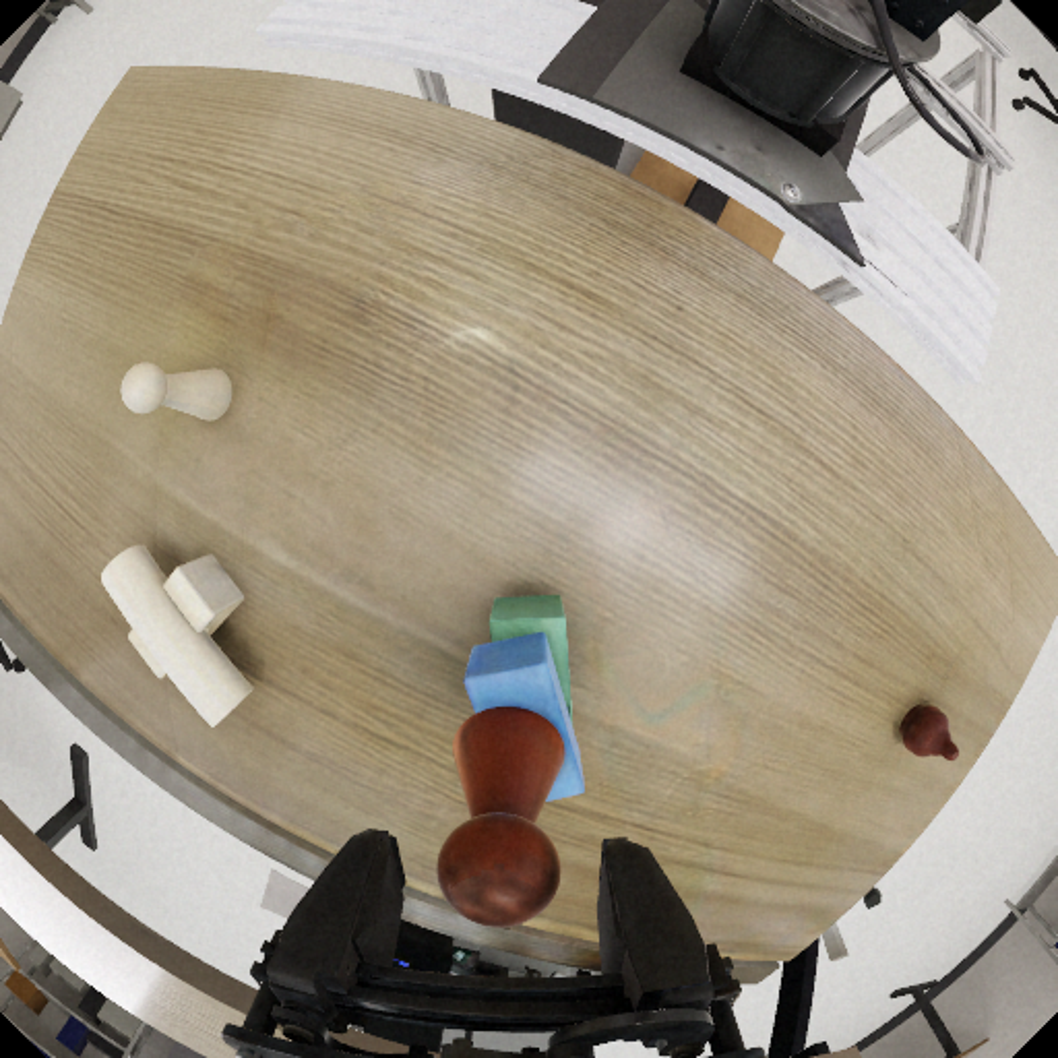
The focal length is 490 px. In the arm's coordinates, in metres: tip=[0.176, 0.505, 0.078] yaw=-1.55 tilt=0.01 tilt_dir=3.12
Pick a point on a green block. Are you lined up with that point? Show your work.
Green block: at (515, 616)
Where the gripper would land: (507, 749)
Gap right in the image ≈ 0.002 m
Gap up in the image ≈ 0.039 m
Image right, in the arm's axes = (cos(yaw), sin(yaw)) = (cos(-1.55), sin(-1.55)) = (0.021, -1.000)
Image up, in the arm's axes = (-sin(yaw), cos(yaw)) = (1.000, 0.021)
Move = gap right · image right + gap up · image up = 0.002 · (0.021, -1.000) + 0.039 · (1.000, 0.021) = (0.039, -0.001) m
Target = tip + move = (0.176, 0.505) + (0.039, -0.001) = (0.215, 0.504) m
Length of the move = √(0.039² + (-0.001)²) = 0.039 m
Lined up (within 0.02 m)? 0.039 ≥ 0.02, so no
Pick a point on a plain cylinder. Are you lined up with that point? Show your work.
Plain cylinder: at (193, 666)
Where the gripper would land: (507, 749)
Gap right in the image ≈ -0.142 m
Gap up in the image ≈ 0.014 m
Image right, in the arm's axes = (cos(yaw), sin(yaw)) = (cos(-1.55), sin(-1.55)) = (0.021, -1.000)
Image up, in the arm's axes = (-sin(yaw), cos(yaw)) = (1.000, 0.021)
Move = gap right · image right + gap up · image up = -0.142 · (0.021, -1.000) + 0.014 · (1.000, 0.021) = (0.011, 0.142) m
Target = tip + move = (0.176, 0.505) + (0.011, 0.142) = (0.187, 0.647) m
Length of the move = √(0.011² + 0.142²) = 0.142 m
Lined up (within 0.02 m)? 0.142 ≥ 0.02, so no
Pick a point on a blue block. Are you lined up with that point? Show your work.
Blue block: at (532, 689)
Where the gripper would land: (507, 749)
Gap right in the image ≈ 0.009 m
Gap up in the image ≈ 0.025 m
Image right, in the arm's axes = (cos(yaw), sin(yaw)) = (cos(-1.55), sin(-1.55)) = (0.021, -1.000)
Image up, in the arm's axes = (-sin(yaw), cos(yaw)) = (1.000, 0.021)
Move = gap right · image right + gap up · image up = 0.009 · (0.021, -1.000) + 0.025 · (1.000, 0.021) = (0.025, -0.008) m
Target = tip + move = (0.176, 0.505) + (0.025, -0.008) = (0.201, 0.497) m
Length of the move = √(0.025² + (-0.008)²) = 0.026 m
Lined up (within 0.02 m)? 0.026 ≥ 0.02, so no
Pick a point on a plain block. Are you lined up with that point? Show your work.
Plain block: at (207, 606)
Where the gripper would land: (507, 749)
Gap right in the image ≈ -0.135 m
Gap up in the image ≈ 0.039 m
Image right, in the arm's axes = (cos(yaw), sin(yaw)) = (cos(-1.55), sin(-1.55)) = (0.021, -1.000)
Image up, in the arm's axes = (-sin(yaw), cos(yaw)) = (1.000, 0.021)
Move = gap right · image right + gap up · image up = -0.135 · (0.021, -1.000) + 0.039 · (1.000, 0.021) = (0.036, 0.136) m
Target = tip + move = (0.176, 0.505) + (0.036, 0.136) = (0.212, 0.641) m
Length of the move = √(0.036² + 0.136²) = 0.141 m
Lined up (within 0.02 m)? 0.141 ≥ 0.02, so no
